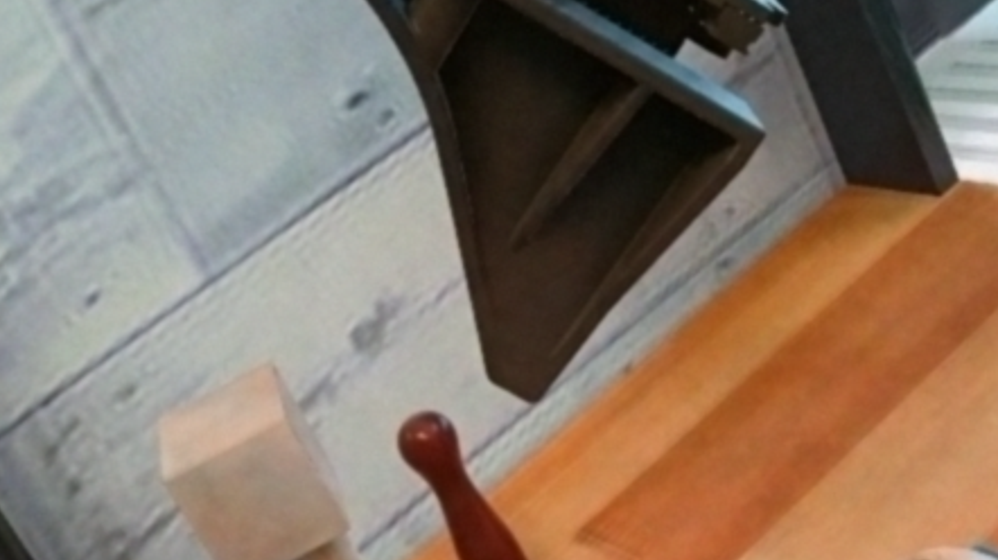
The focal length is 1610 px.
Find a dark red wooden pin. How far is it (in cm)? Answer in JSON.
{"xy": [470, 527], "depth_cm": 46.1}
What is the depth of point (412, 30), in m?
0.29
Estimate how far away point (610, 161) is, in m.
0.32
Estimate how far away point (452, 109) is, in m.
0.31
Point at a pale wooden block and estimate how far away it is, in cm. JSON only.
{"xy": [249, 448], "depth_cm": 32.1}
